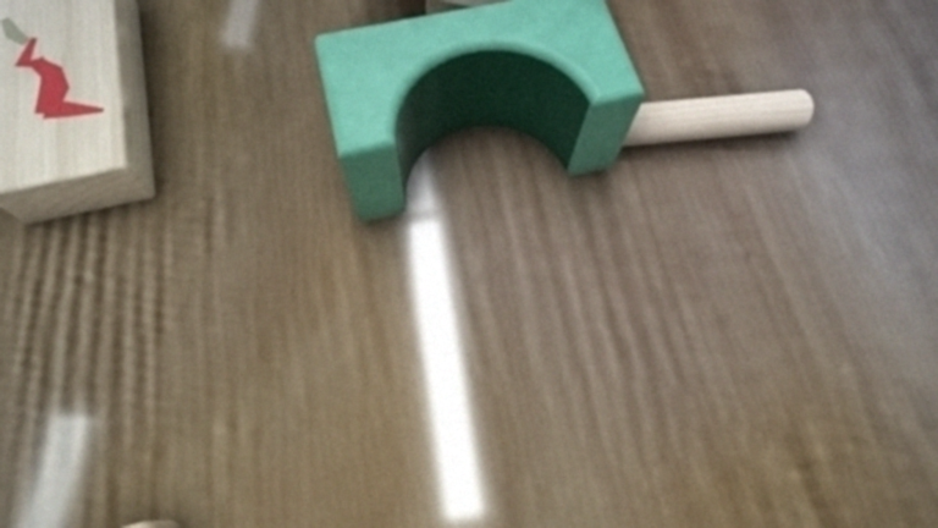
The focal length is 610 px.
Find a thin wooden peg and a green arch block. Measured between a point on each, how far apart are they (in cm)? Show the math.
Thin wooden peg: pixel (665, 121), depth ~ 13.8 cm
Green arch block: pixel (530, 45), depth ~ 11.9 cm
Offset in the image plane ~ 3.4 cm
Depth offset = 13.8 - 11.9 = 1.9 cm
Distance = sqrt(offset in the image plane**2 + depth offset**2) = sqrt(3.4**2 + 1.9**2) = 3.9 cm
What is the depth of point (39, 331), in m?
0.125
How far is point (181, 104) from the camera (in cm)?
14.6
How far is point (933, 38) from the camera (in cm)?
16.0
